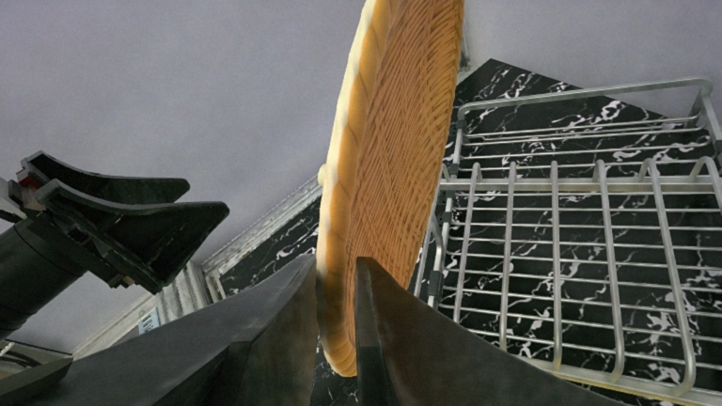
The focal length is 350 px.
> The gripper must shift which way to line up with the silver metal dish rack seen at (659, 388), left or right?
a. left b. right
b.
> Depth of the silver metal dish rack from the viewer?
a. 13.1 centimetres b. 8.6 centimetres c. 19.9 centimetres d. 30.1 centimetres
c.
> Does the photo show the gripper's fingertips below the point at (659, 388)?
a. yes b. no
b.
